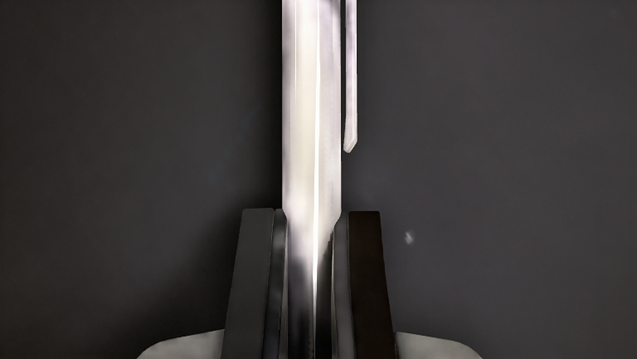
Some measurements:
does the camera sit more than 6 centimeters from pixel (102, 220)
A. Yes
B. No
A.

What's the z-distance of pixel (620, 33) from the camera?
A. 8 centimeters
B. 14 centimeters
B.

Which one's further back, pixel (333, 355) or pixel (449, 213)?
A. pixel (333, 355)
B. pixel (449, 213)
B.

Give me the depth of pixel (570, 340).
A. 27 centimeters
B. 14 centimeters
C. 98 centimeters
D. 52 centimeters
B.

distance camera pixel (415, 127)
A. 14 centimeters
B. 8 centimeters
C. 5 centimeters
A.

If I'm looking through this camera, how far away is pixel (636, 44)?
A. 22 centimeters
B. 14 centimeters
B.

